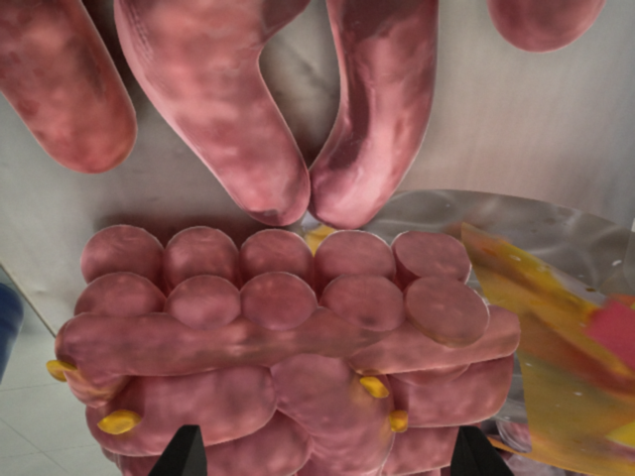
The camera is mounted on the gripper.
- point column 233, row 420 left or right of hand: Left
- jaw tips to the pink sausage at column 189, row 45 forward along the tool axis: 11.2 cm
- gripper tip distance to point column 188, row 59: 12.4 cm
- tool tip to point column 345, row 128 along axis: 14.3 cm
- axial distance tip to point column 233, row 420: 8.4 cm
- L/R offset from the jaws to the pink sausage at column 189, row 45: Left: 4.1 cm
